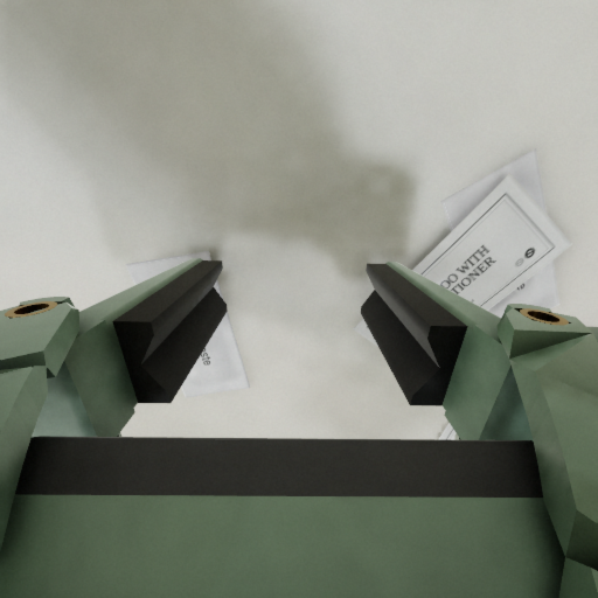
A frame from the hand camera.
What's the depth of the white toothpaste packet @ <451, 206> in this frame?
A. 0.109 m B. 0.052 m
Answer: A.
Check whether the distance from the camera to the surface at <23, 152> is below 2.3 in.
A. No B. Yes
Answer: A.
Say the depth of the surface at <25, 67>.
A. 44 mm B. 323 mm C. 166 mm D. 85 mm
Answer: D.
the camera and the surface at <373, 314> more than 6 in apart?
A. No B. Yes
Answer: A.
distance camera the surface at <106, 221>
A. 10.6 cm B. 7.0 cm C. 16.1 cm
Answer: A.
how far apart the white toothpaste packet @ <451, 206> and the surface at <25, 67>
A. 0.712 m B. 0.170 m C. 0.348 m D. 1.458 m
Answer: B.
